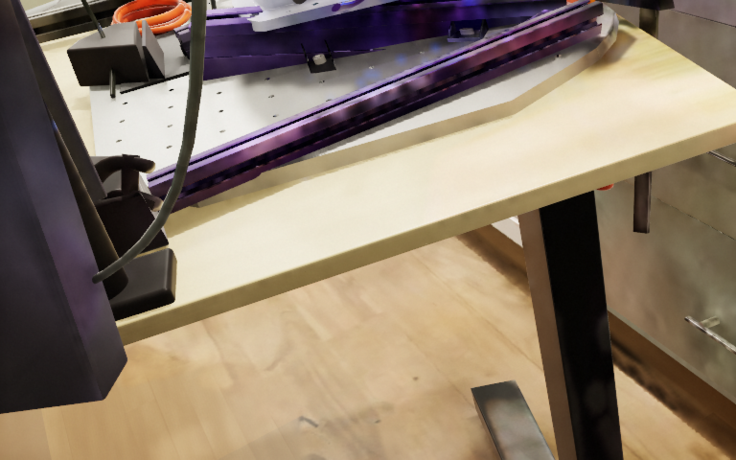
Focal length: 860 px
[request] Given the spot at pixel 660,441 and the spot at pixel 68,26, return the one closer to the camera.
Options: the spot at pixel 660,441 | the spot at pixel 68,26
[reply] the spot at pixel 68,26
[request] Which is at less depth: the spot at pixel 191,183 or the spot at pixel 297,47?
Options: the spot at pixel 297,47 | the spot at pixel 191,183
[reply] the spot at pixel 191,183
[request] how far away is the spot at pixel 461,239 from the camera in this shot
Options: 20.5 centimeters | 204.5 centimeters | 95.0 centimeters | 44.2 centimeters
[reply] 204.5 centimeters
